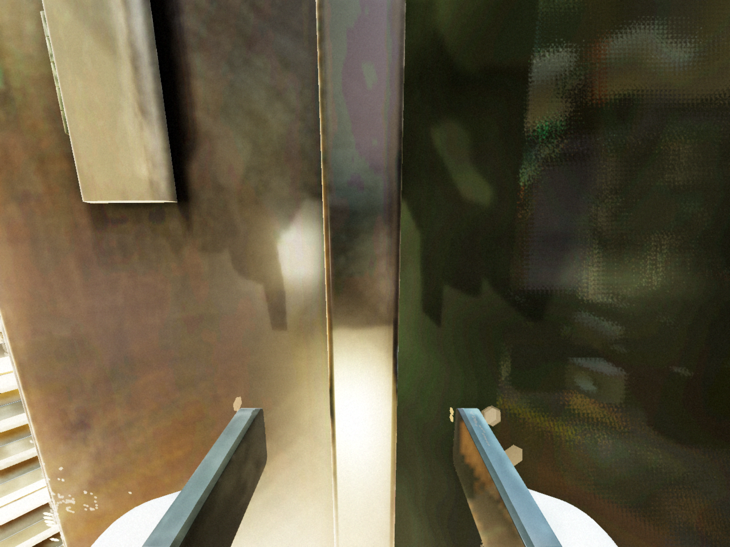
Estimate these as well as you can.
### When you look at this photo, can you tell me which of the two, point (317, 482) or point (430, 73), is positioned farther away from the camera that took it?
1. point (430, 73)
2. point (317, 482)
2

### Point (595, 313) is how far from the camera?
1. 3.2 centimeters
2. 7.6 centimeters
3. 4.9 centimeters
2

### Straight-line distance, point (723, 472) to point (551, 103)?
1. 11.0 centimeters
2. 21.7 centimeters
1

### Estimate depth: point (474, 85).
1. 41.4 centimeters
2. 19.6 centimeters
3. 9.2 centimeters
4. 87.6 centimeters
3

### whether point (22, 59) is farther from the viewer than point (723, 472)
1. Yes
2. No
1

